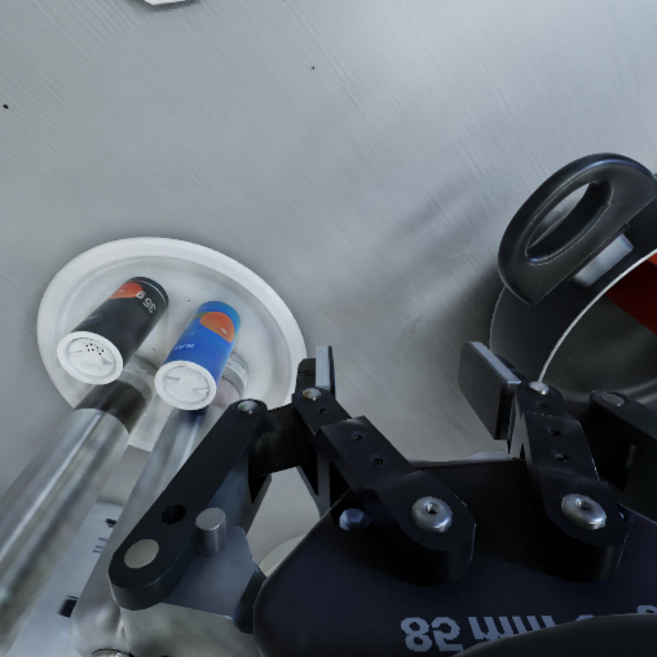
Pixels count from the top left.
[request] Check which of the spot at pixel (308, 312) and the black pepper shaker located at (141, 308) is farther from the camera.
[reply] The spot at pixel (308, 312).
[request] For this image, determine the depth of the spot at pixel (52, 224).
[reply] Approx. 30.4 cm.
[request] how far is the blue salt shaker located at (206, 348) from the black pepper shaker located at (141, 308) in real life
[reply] Approx. 6.2 cm.
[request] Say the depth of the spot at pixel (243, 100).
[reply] Approx. 26.2 cm.
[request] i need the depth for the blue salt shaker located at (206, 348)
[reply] Approx. 27.7 cm.
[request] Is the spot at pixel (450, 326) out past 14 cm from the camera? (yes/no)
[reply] Yes.
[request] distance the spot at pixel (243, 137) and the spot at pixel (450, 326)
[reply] Approx. 22.5 cm.
